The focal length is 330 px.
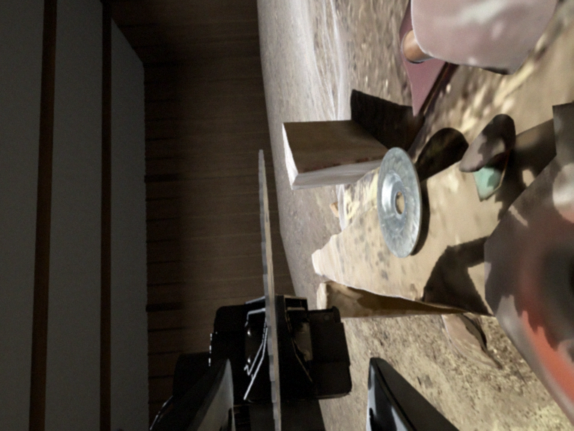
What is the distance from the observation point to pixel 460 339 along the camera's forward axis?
0.922m

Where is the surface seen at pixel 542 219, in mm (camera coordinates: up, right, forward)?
(-2, 98, 126)

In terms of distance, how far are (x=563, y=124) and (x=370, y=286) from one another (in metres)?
0.321

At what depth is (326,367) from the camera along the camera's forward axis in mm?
233

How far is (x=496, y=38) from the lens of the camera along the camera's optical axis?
137 millimetres

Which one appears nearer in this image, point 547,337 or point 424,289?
point 547,337

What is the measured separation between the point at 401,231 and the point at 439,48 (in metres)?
0.144

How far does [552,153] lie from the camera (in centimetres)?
13.1

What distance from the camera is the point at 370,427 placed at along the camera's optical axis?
0.083 meters

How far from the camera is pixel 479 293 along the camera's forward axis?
0.188 meters

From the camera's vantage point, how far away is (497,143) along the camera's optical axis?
0.496ft

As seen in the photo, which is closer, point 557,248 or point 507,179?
point 557,248

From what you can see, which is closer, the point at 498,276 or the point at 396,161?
the point at 498,276

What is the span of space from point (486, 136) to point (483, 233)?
53mm

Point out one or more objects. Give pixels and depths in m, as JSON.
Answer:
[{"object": "circular saw blade", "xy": [270, 324], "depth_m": 0.091}, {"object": "grey grinding disc", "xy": [404, 230], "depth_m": 0.263}, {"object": "small scrap", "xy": [479, 157], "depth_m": 0.165}, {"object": "brown wooden block", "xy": [308, 163], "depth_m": 0.345}, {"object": "flat brown stone", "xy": [474, 349], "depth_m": 0.889}]

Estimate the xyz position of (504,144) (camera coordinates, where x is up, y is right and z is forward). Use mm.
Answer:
(32, 96, 146)

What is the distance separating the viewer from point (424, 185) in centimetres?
24.1

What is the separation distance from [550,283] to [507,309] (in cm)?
2.6
